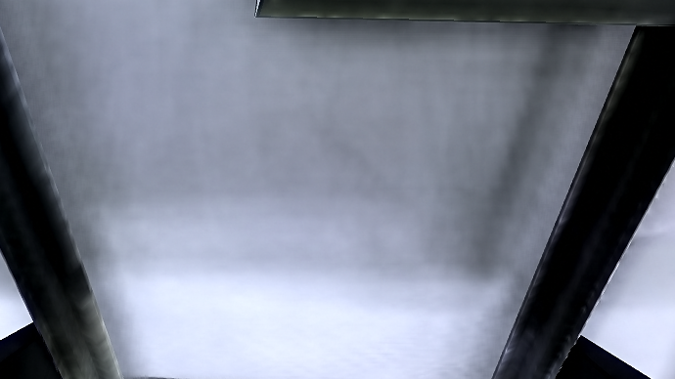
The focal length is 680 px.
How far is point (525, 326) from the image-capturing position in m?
0.113

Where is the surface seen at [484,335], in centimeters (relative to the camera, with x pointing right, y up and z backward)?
(2.9, -2.9, -13.3)

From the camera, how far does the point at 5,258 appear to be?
0.290 feet

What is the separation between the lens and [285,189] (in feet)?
0.344

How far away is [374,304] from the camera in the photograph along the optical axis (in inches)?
4.96

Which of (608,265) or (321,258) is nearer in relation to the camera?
(608,265)

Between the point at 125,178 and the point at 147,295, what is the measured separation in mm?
30

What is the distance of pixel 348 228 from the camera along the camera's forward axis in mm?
111

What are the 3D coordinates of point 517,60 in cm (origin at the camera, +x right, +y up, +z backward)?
(2.3, 1.7, -8.9)

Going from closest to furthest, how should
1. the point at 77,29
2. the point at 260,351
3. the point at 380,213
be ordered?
the point at 77,29 < the point at 380,213 < the point at 260,351

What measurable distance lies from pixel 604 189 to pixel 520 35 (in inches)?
0.91

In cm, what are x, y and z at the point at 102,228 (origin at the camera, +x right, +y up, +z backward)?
(-3.9, -0.6, -11.1)

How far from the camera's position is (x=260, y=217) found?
109mm

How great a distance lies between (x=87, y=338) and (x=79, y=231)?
0.061 feet

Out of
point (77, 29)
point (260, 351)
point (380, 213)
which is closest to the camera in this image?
point (77, 29)

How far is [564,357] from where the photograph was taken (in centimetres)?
10.8

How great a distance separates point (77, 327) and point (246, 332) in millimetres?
34

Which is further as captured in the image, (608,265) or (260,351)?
(260,351)

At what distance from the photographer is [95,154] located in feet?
0.328

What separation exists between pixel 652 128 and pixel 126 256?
0.275 ft

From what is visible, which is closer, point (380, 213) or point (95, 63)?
point (95, 63)

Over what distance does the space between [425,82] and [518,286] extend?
49 mm

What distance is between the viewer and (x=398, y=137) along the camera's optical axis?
0.321 feet
